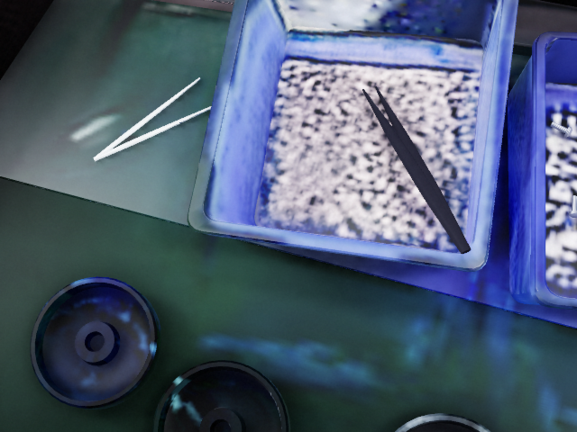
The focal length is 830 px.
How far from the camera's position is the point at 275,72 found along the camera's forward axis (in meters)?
0.43

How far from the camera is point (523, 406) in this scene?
1.264 ft

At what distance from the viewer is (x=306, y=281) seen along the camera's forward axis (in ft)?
1.36

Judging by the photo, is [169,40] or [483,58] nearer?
[483,58]

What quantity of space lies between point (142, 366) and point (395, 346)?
0.12 metres

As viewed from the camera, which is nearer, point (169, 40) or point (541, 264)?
point (541, 264)

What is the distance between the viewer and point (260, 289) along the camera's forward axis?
418 millimetres

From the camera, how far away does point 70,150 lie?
17.88 inches

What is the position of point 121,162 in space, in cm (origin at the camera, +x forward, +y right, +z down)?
(44.8, -9.1, -2.9)

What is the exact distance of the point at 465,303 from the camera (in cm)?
40.3

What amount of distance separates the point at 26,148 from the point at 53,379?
0.435ft

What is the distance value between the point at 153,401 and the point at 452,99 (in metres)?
0.21

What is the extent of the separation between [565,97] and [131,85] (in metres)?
0.23

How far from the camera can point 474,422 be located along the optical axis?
0.37 m

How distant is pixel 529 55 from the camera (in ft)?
1.43

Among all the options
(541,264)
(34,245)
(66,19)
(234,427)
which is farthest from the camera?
(66,19)

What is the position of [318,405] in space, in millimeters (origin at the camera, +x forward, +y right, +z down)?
(397, 14, 91)
